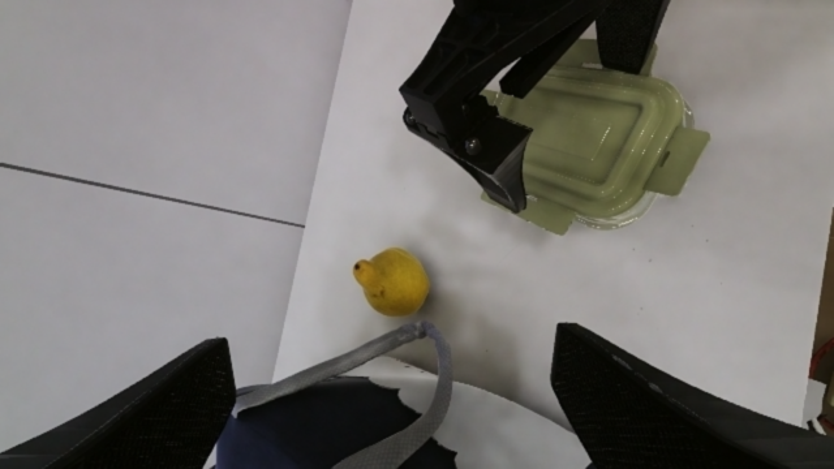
Question: Distance the end effector must still advance to draw level with the yellow pear at (392, 279)?
A: 36.6 in B: 18.5 in C: 4.8 in D: 9.4 in
Answer: D

Question: Which one's closer to my fingers, pixel (747, 51) or pixel (770, 248)?
A: pixel (770, 248) B: pixel (747, 51)
Answer: A

Question: Which way is pixel (719, 293) from the fingertips, left or right, and how far?
A: left by 8.3 in B: right by 8.3 in
Answer: B

Question: how far do the fingers have to go forward to get to pixel (719, 293)
A: 1.3 in B: 2.4 in C: 0.7 in D: 4.4 in
Answer: D

